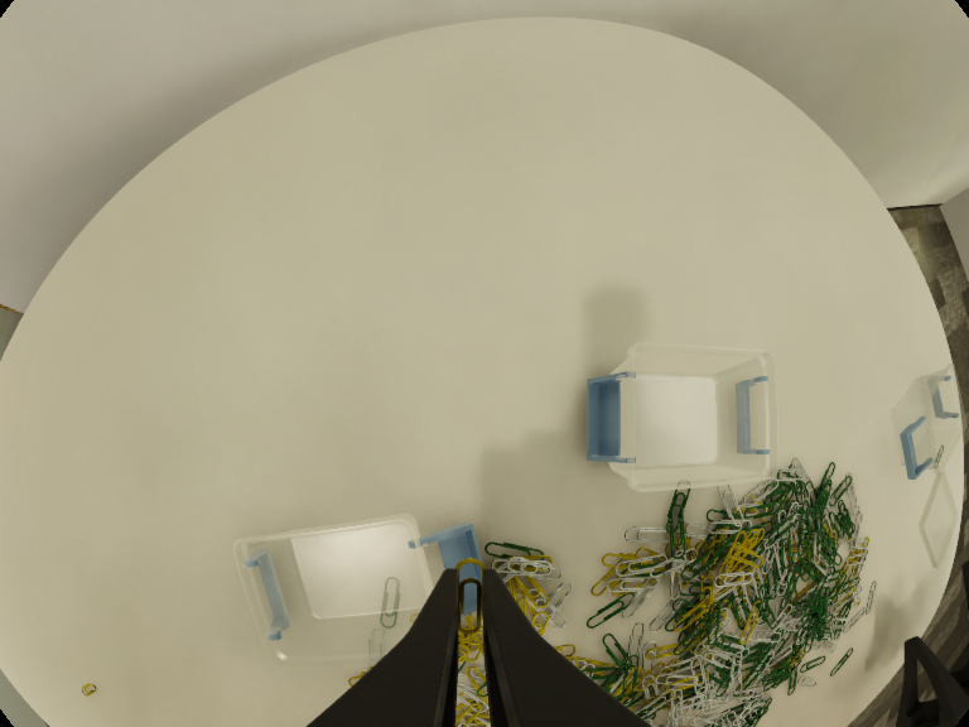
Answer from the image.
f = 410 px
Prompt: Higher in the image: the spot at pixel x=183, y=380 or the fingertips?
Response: the spot at pixel x=183, y=380

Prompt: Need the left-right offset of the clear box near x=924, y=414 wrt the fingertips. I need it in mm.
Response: right 316 millimeters

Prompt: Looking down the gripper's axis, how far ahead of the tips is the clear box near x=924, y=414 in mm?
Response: 60 millimeters

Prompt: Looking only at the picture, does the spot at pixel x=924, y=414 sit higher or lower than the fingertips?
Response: higher

